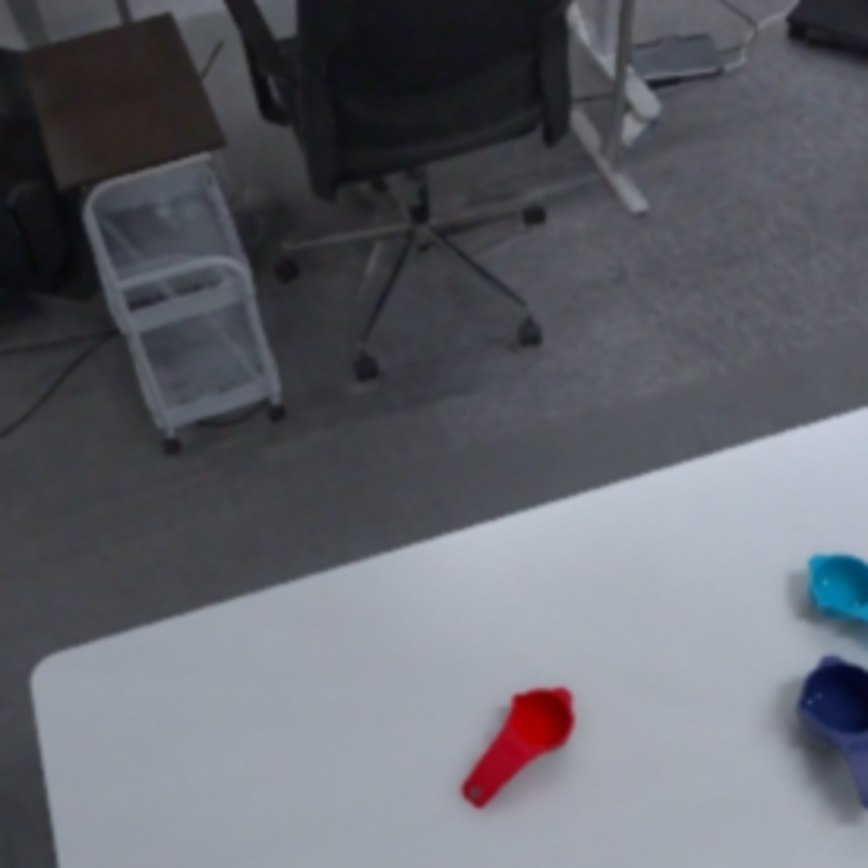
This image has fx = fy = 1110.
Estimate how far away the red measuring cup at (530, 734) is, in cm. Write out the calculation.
Real size: about 11.3 cm
Edges: (498, 791), (557, 688)
Apparent size = sqrt((557 - 498)^2 + (791 - 688)^2) = 119 px
Distance = focal length * real size / apparent size = 1110 * 11.3 / 119 = 105.4 cm
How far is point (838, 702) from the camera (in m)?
1.050
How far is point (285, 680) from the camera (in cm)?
112.1
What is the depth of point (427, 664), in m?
1.115
